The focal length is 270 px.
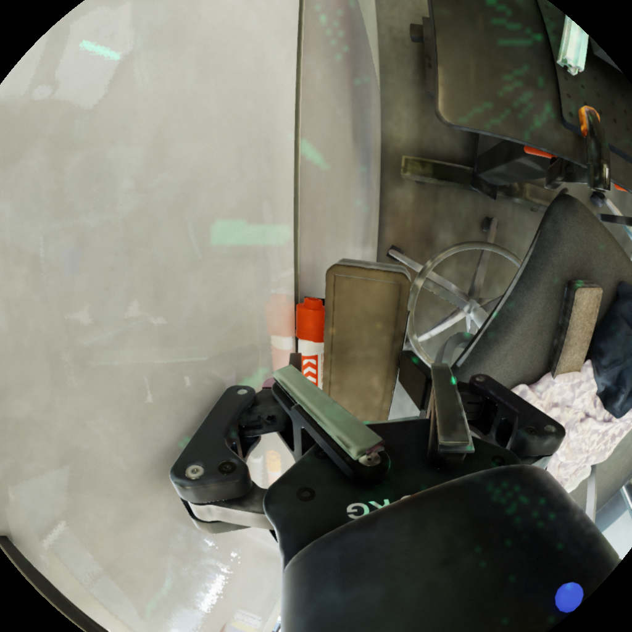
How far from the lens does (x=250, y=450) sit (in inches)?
4.13

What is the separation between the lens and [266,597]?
0.184 metres

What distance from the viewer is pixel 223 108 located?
77mm

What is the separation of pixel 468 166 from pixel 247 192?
1047 mm

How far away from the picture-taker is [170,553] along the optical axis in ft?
0.224

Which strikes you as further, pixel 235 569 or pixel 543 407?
pixel 543 407

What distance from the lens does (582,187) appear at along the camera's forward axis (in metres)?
0.634

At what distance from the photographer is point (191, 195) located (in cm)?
7.6

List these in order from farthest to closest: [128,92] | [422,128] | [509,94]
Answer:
[422,128] > [509,94] > [128,92]

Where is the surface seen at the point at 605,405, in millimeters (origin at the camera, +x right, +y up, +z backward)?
(456, -141, -230)

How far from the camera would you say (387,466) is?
0.063m

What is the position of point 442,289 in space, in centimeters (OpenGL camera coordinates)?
(39.1, 8.3, -77.2)

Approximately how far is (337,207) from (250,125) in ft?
0.620

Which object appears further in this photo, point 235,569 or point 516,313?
point 516,313

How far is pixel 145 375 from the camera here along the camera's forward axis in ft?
0.220

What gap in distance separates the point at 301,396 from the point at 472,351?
0.312 metres

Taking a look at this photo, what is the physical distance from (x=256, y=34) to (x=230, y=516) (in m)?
0.194
